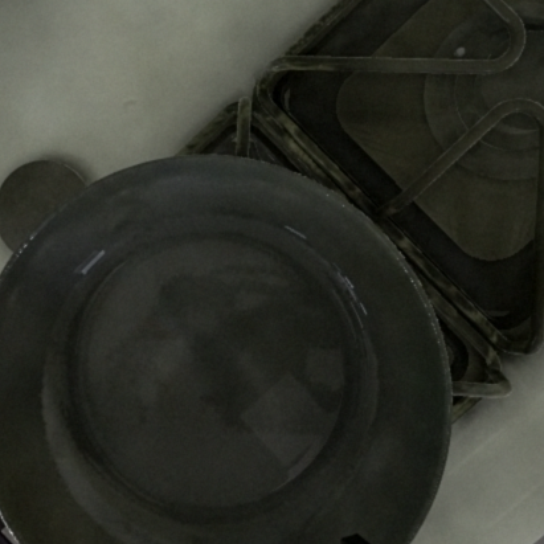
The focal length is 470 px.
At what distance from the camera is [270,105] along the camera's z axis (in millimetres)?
264

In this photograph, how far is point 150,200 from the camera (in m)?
0.218

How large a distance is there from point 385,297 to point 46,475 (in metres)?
0.182

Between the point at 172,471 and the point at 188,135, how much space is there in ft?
0.618

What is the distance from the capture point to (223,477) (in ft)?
0.811

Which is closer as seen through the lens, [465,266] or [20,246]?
[20,246]

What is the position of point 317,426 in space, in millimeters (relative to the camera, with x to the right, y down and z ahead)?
(21, 77, 246)

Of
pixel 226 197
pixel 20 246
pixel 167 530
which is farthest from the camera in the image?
pixel 167 530

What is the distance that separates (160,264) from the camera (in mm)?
238

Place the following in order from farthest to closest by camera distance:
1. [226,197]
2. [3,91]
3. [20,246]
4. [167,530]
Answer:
[3,91] → [167,530] → [226,197] → [20,246]

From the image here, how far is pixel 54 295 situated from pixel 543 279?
241 mm

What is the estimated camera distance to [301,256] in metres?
0.237

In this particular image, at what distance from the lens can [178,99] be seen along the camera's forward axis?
0.276m

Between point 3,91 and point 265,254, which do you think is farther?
point 3,91

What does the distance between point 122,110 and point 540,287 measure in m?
0.250

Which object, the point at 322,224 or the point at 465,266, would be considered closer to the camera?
the point at 322,224

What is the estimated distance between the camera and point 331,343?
0.242m

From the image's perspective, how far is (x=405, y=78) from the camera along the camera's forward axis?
0.289m

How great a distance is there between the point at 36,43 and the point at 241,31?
0.130 meters

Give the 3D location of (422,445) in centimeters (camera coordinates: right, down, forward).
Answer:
(6.3, 7.3, 21.4)

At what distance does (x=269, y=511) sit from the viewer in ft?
0.809

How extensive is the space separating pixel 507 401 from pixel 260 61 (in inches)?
9.58

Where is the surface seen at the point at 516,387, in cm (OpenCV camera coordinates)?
(13.7, 6.4, 28.7)
